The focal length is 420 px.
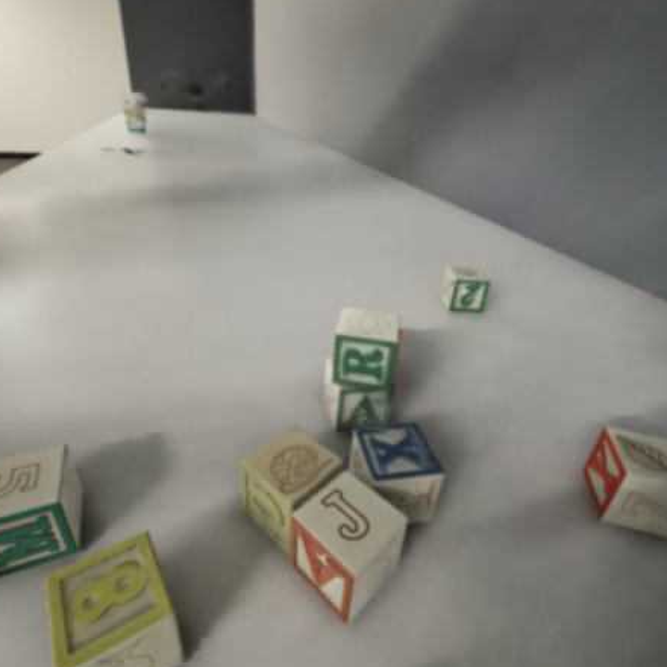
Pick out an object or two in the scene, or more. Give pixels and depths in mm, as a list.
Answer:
- paper cup (135, 123): 1318 mm
- letter block (93, 649): 109 mm

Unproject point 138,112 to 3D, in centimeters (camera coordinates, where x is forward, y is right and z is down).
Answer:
(130.6, -62.9, -71.2)

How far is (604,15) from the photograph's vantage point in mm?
443

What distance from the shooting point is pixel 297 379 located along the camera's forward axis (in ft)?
0.875

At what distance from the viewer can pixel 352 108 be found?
111.6cm

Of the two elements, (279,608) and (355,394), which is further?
(355,394)

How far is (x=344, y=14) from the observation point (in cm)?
110.2

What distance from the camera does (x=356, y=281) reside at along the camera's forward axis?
16.17 inches

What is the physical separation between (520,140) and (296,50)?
1379 millimetres

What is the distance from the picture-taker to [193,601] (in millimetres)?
150

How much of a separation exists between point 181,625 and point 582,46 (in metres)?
0.627

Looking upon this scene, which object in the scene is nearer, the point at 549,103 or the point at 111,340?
the point at 111,340

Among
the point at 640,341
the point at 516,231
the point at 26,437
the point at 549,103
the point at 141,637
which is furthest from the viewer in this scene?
the point at 516,231

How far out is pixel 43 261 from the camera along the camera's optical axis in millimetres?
401

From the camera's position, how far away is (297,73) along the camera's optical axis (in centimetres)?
160.1

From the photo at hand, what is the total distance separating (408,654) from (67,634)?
0.104m

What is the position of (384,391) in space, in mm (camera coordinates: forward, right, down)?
(212, 25, 29)

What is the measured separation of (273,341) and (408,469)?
6.26 inches
